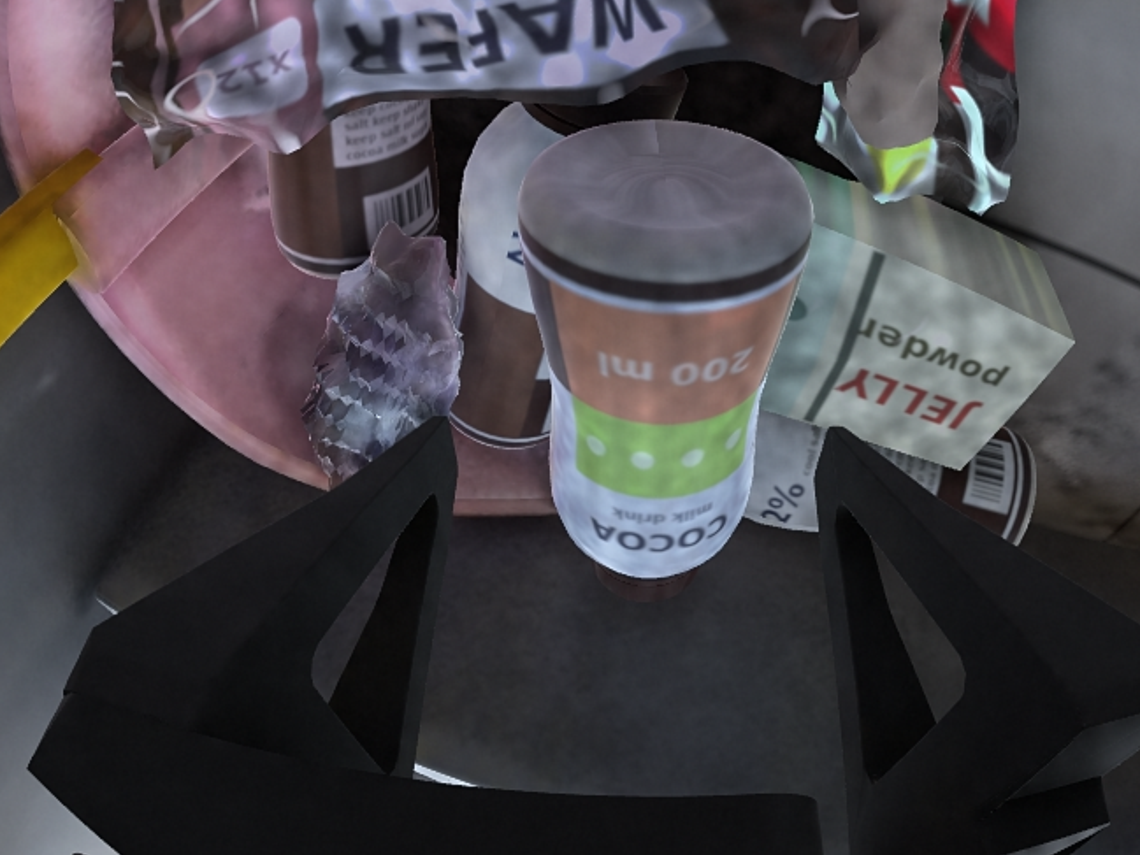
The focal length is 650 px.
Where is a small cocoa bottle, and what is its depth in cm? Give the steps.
Location: (634, 443)
Endpoints: (548, 361), (783, 331)
Apparent size = √((783 − 548)² + (361 − 331)²) = 237 px
Actual size ≈ 4.5 cm
Distance from the camera = focal length × actual size / apparent size = 650 × 4.5 / 237 = 12.3 cm
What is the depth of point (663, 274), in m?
0.095
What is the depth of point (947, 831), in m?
0.061
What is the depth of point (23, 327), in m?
0.150
